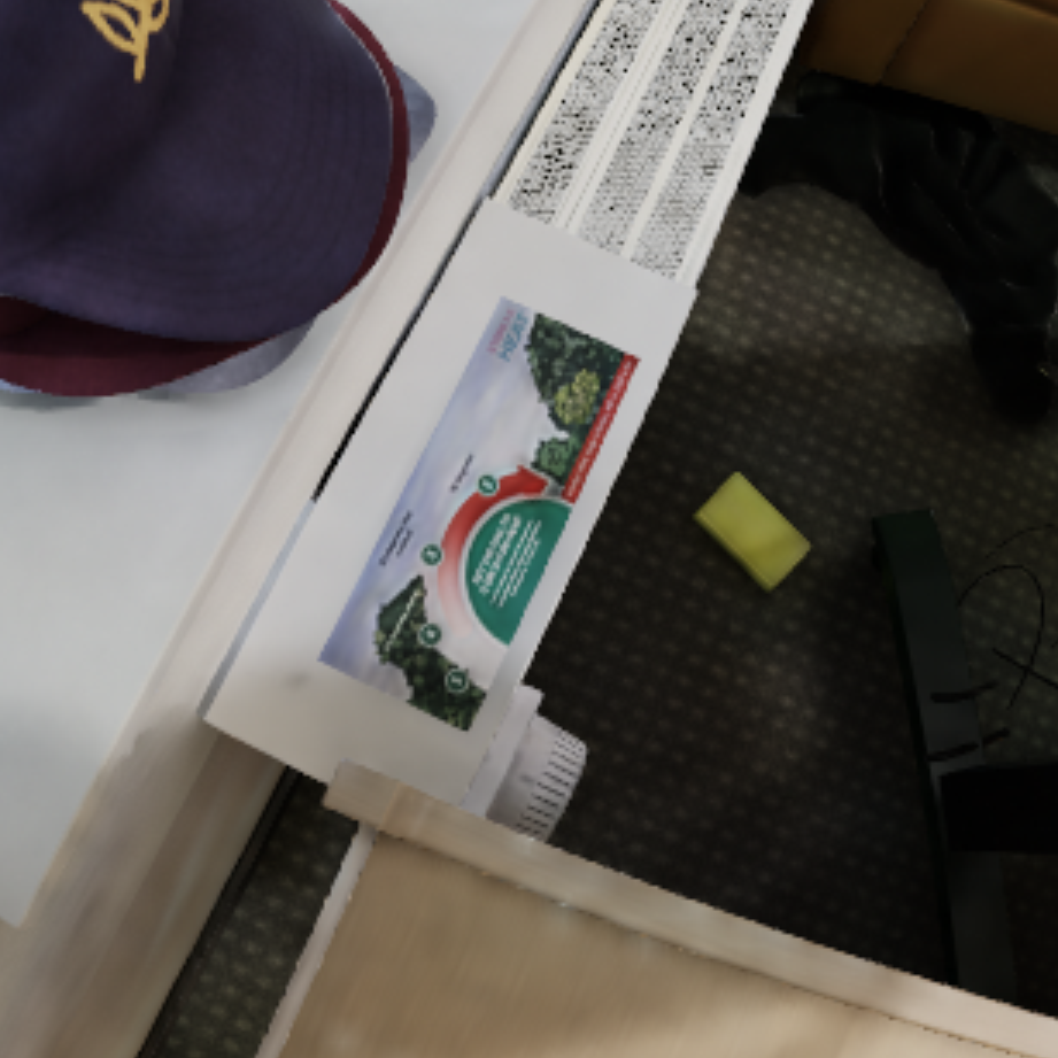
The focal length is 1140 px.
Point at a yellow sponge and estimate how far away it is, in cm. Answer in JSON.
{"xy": [739, 529], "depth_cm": 115.0}
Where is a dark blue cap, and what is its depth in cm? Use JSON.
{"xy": [43, 74], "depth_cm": 27.1}
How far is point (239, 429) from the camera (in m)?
0.371
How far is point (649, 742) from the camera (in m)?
1.104
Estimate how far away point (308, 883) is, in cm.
105.2
